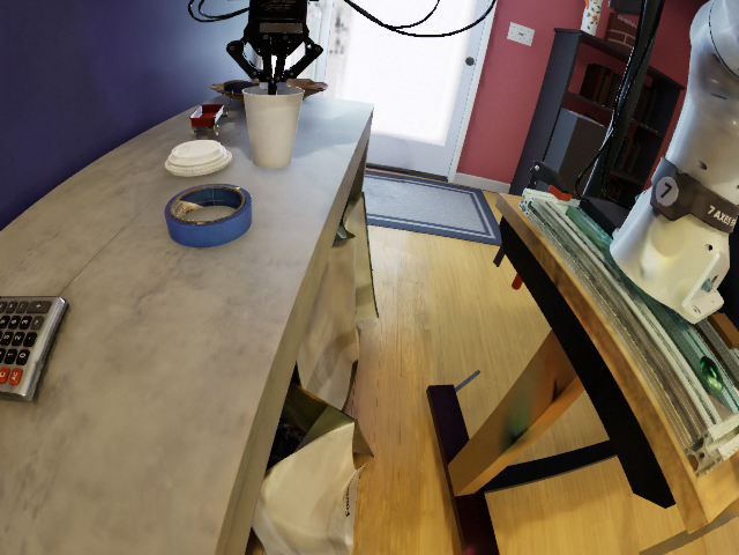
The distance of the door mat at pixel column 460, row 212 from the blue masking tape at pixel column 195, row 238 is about 1978 mm.
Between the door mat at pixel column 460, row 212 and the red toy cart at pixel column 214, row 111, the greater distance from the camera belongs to the door mat.
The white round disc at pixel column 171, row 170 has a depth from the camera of 423 mm.
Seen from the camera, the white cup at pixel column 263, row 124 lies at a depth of 420 mm.
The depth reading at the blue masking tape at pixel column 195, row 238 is 307 mm.
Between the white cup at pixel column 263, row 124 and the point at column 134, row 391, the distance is 361 mm.
